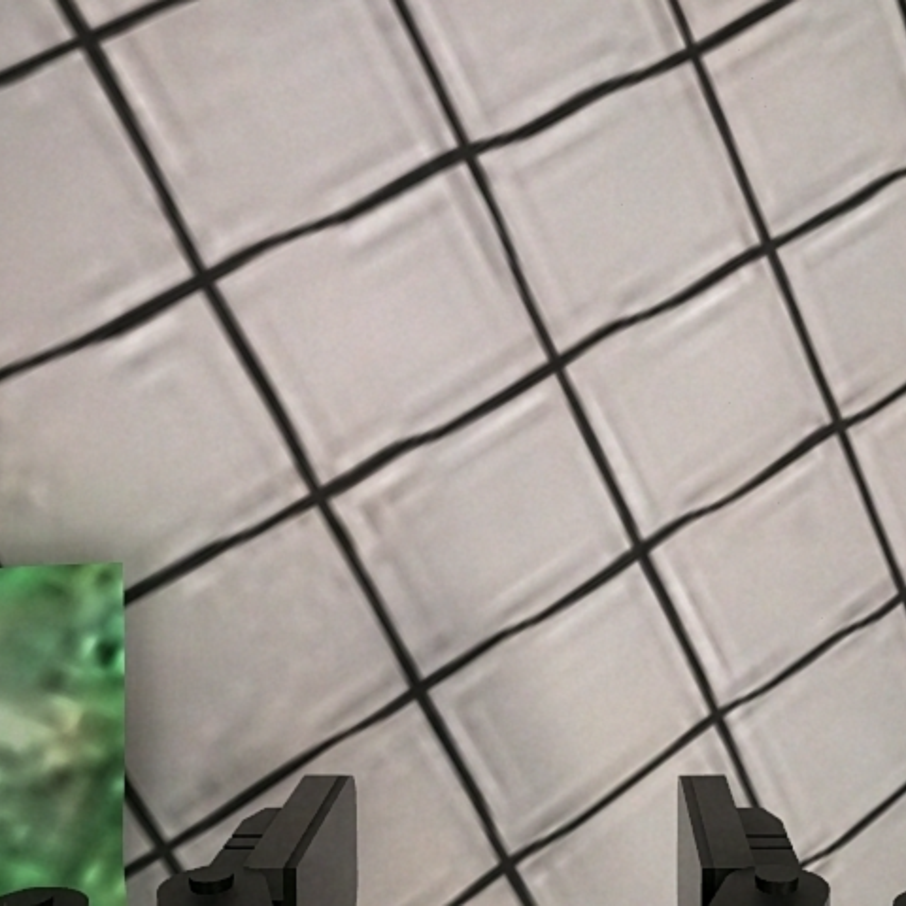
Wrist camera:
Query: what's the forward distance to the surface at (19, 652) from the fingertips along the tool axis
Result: 0.3 inches.
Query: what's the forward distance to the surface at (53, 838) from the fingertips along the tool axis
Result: 0.3 inches.
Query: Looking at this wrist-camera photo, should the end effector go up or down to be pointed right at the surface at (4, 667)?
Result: Up.
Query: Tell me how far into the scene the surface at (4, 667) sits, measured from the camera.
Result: 7.8 inches.
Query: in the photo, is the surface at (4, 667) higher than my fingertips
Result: Yes.
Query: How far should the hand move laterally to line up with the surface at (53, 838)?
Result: 2.8 inches to the left.
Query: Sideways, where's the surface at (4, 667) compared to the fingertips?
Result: 3.0 inches to the left.
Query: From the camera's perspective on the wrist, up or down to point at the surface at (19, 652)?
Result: Up.
